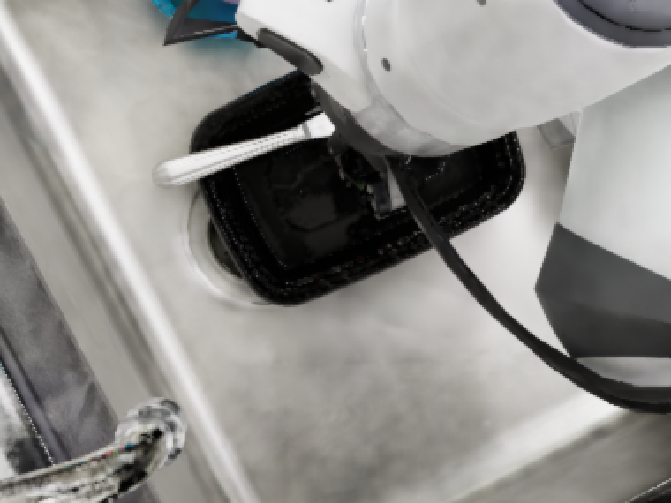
| the faucet spout at (145, 449) range from camera | 271mm |
| sensor-to-spot at pixel (180, 62) distance | 653mm |
| the knife at (195, 170) depth estimate | 602mm |
| d(the spot at pixel (99, 256), the faucet spout at (145, 449)) | 391mm |
| the spot at pixel (101, 500) depth (from camera) | 249mm |
| the spot at pixel (348, 75) depth estimate | 360mm |
| the spot at pixel (618, 329) depth | 291mm |
| depth at the spot at pixel (325, 15) | 363mm |
